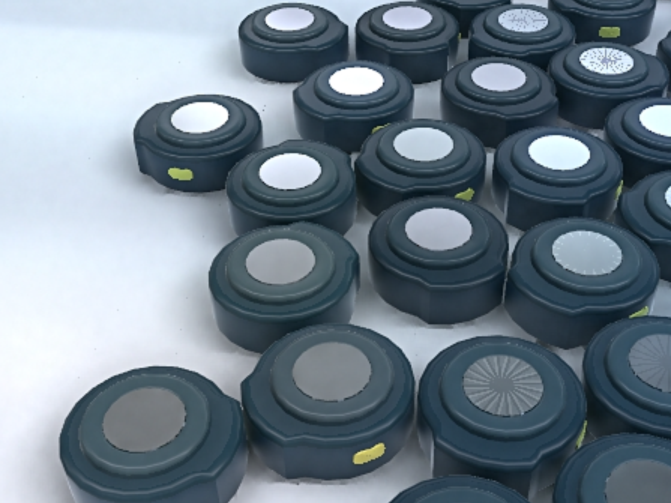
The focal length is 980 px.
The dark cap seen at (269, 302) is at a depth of 18.8 cm.
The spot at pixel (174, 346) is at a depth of 19.6 cm.
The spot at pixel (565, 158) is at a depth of 21.9 cm.
